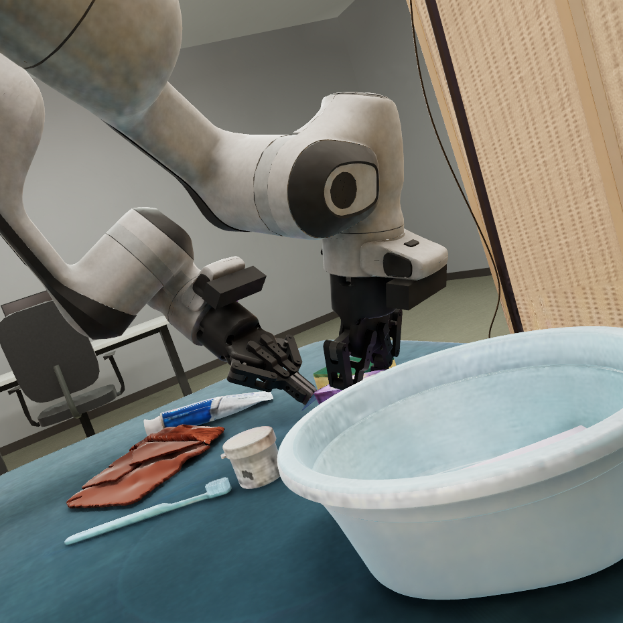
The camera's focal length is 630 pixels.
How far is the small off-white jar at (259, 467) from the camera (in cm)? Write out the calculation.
Real size: about 3.4 cm
Edge pixels: (254, 454), (266, 484)
Apparent size = sqrt((266 - 254)^2 + (484 - 454)^2) = 32 px
Depth = focal length * real size / apparent size = 630 * 3.4 / 32 = 66.9 cm
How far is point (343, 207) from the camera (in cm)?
57.2
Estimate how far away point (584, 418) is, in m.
0.469
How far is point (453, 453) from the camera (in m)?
0.523
